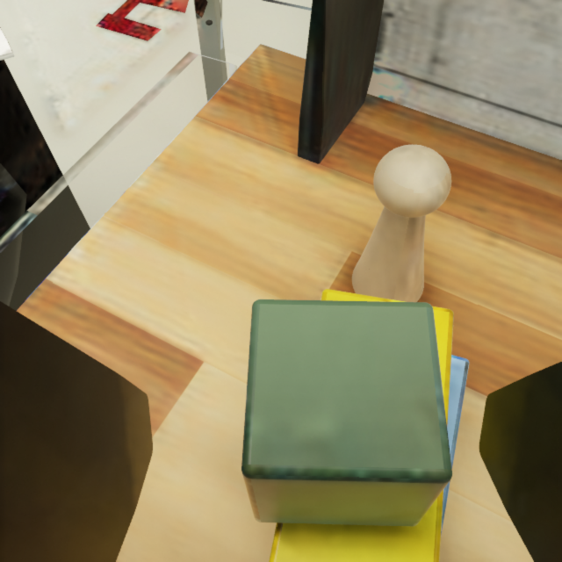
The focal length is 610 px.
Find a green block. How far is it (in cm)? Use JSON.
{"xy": [356, 406], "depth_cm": 8.8}
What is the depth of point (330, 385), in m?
0.090
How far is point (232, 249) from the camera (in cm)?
21.4
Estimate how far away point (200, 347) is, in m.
0.193
